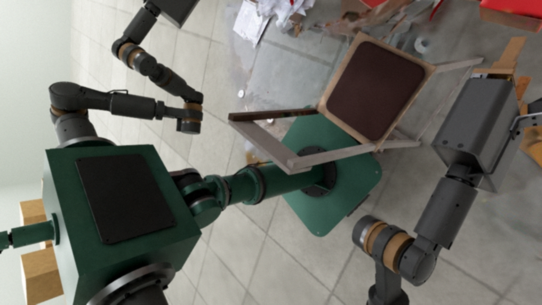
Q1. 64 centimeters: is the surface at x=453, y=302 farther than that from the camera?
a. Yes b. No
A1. a

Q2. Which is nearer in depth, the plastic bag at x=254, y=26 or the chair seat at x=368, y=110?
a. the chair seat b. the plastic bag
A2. a

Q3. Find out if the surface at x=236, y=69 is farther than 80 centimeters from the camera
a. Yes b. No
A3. a

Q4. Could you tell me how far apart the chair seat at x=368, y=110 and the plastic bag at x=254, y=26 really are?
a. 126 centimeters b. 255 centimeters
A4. a

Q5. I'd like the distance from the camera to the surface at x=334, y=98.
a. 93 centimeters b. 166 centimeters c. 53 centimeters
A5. a

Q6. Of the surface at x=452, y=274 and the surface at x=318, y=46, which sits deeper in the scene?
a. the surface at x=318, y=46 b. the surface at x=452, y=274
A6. a

